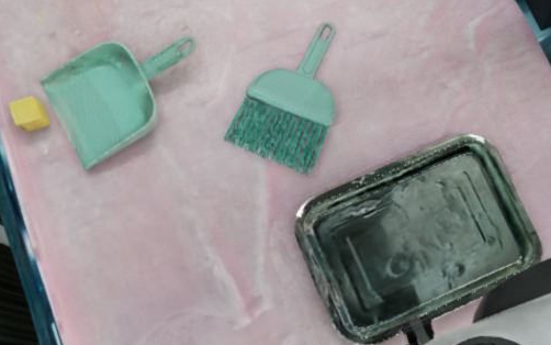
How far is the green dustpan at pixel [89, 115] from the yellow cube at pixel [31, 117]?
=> 73 mm
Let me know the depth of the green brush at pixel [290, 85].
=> 1034 mm
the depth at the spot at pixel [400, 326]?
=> 926 mm
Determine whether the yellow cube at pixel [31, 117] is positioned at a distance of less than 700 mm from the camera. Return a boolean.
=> false
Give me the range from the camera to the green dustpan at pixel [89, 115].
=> 1058 mm
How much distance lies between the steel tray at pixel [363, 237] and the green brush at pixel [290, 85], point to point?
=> 217 mm
